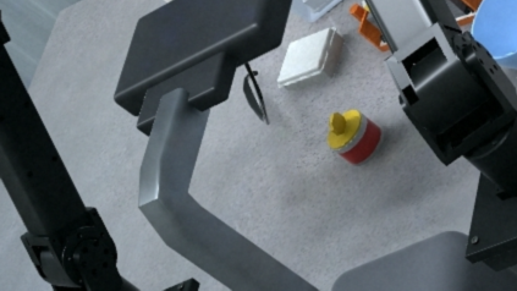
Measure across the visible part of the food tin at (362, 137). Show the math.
Physical size ~ 4.9 cm
Opposite edges: (344, 158), (375, 124)
Apparent size = sqrt((375 - 344)**2 + (158 - 124)**2) = 46 px
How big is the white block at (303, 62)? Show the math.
Physical size ~ 8.1 cm
Opposite edges: (279, 72), (342, 49)
Apparent size = sqrt((342 - 279)**2 + (72 - 49)**2) = 67 px
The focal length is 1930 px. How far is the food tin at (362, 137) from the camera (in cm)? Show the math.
Depth = focal length * physical size / apparent size = 1930 * 4.9 / 46 = 205.6 cm
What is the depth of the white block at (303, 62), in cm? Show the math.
Depth = focal length * physical size / apparent size = 1930 * 8.1 / 67 = 233.3 cm
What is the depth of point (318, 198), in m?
2.097
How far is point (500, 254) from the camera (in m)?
1.632
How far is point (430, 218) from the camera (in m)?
1.929
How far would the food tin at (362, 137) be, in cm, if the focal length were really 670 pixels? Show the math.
Depth = focal length * physical size / apparent size = 670 * 4.9 / 46 = 71.4 cm
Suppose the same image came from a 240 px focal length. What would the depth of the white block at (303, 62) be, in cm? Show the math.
Depth = focal length * physical size / apparent size = 240 * 8.1 / 67 = 29.0 cm
